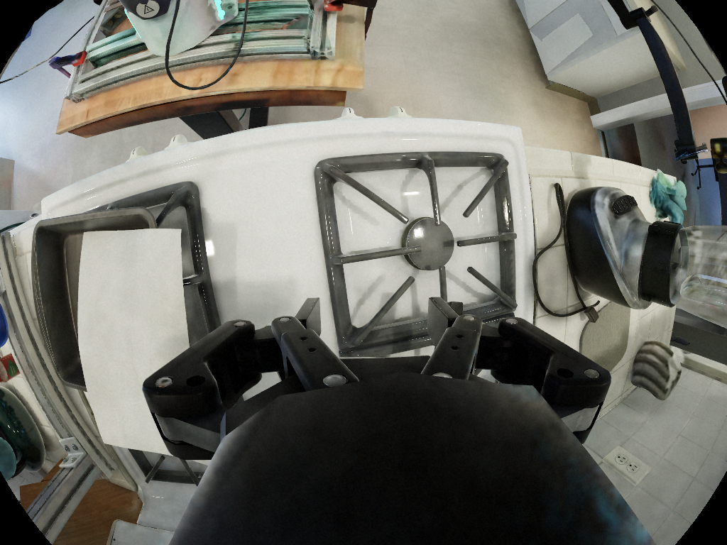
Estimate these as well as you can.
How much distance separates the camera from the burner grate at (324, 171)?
30.1 centimeters
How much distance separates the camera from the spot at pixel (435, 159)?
32.7 centimeters
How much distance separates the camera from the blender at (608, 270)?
31.4 centimeters
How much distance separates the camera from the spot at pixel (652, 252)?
24.3 centimeters
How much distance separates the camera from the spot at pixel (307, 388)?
6.6 centimeters
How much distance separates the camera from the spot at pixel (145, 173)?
26.9 centimeters
